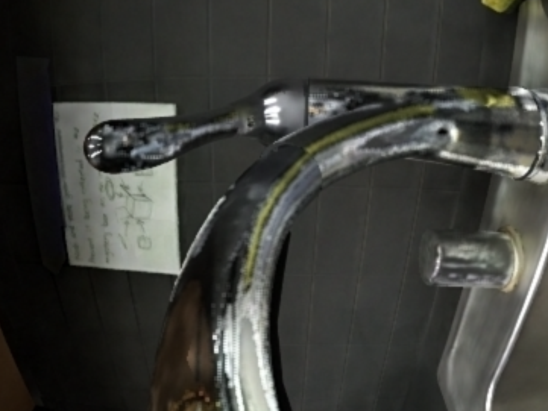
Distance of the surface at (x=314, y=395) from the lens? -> around 20.5 inches
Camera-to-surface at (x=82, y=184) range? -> around 16.0 inches
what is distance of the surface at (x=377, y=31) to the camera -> around 13.6 inches
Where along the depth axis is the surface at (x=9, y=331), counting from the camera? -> around 20.1 inches
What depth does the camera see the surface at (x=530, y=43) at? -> around 10.2 inches
